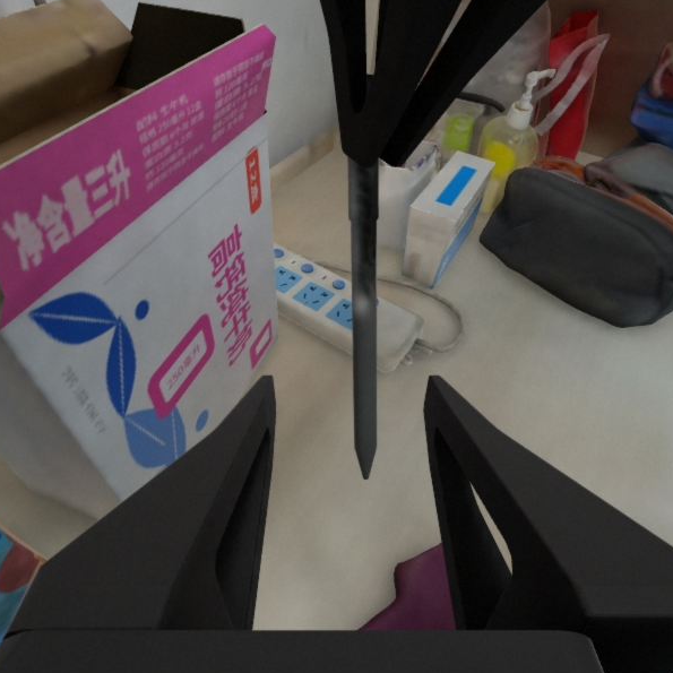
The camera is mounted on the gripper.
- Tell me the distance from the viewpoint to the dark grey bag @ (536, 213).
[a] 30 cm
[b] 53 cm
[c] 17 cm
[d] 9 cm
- b
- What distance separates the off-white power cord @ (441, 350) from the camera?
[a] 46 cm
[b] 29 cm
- a
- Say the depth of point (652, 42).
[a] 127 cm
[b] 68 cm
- b
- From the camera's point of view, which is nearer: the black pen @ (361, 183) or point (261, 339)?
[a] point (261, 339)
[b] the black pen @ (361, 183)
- b
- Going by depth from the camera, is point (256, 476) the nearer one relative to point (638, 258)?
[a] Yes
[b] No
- a
